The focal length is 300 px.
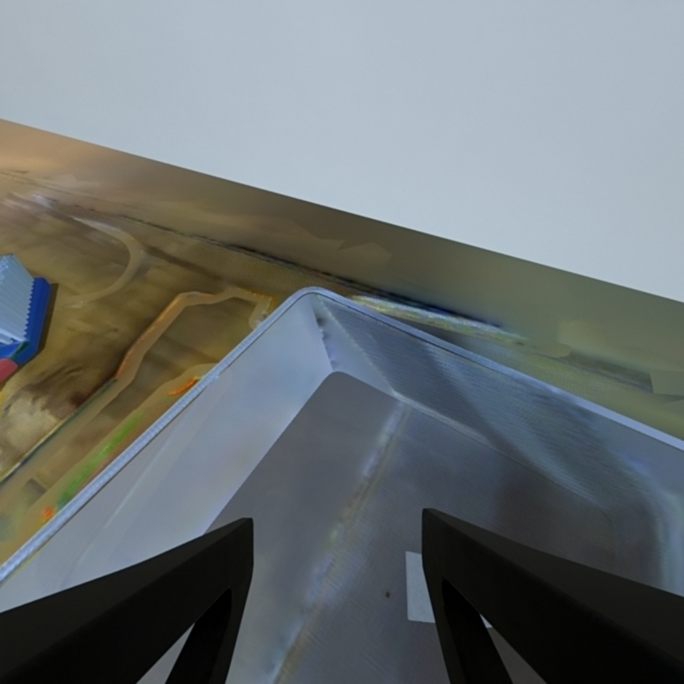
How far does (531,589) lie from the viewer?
33 millimetres

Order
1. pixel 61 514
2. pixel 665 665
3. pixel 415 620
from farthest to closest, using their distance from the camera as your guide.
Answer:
pixel 415 620, pixel 61 514, pixel 665 665

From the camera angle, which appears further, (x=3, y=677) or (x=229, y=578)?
(x=229, y=578)

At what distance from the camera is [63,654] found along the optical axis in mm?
25

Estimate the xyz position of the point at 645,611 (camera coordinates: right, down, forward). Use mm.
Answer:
(26, 23, 25)

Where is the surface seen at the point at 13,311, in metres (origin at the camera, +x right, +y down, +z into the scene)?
(-0.198, -0.018, 0.179)

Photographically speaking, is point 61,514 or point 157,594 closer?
point 157,594

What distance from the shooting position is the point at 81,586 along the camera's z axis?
0.036m

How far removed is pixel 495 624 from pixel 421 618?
0.089 metres

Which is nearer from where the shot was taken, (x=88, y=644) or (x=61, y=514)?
(x=88, y=644)

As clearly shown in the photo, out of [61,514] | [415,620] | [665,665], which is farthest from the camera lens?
[415,620]

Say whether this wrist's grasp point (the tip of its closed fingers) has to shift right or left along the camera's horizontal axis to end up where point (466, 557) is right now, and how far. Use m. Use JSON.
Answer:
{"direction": "right", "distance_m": 0.021}

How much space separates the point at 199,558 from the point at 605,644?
50mm

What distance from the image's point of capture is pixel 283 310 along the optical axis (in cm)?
13.8

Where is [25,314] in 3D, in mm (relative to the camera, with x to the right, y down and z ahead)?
(-199, -17, 187)

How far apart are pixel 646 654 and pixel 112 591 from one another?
50mm

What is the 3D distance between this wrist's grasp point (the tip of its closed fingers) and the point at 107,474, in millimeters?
73

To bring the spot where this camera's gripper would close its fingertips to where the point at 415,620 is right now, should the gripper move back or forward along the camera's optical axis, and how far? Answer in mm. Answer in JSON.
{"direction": "forward", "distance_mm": 31}

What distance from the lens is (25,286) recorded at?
19.8cm

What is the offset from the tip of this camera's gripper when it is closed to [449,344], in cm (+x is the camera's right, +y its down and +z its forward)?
(4.7, -4.8, 5.4)

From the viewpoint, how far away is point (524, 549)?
0.041 m

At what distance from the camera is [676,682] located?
1.9 cm

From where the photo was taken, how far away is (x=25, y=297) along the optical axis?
0.194 meters

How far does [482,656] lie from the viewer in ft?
0.164

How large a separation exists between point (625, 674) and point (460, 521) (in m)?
0.036
